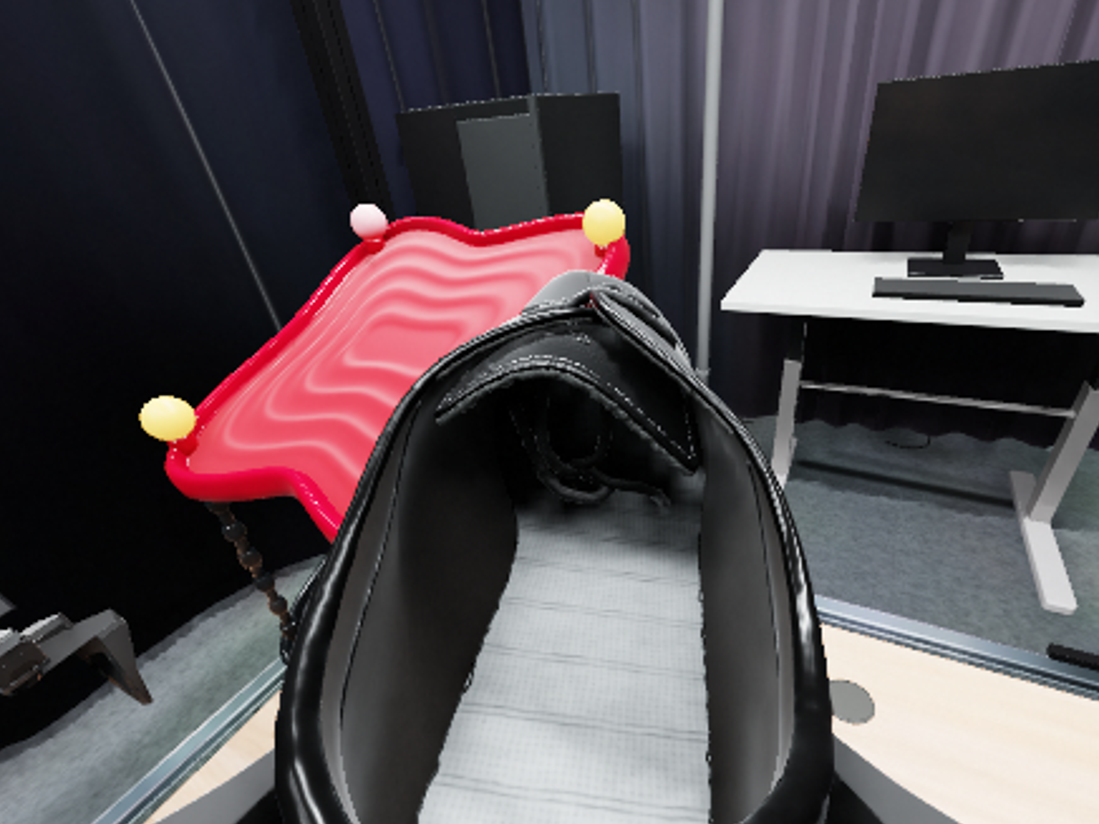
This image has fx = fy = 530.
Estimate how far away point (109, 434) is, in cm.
128.6
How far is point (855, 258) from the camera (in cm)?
166.9
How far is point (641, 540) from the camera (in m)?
0.170
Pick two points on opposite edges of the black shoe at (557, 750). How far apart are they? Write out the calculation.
Actual size ≈ 6.2 cm
Opposite edges: (285, 677), (823, 823)
Size in the image = sqrt((823 - 285)^2 + (823 - 677)^2) = 557 px
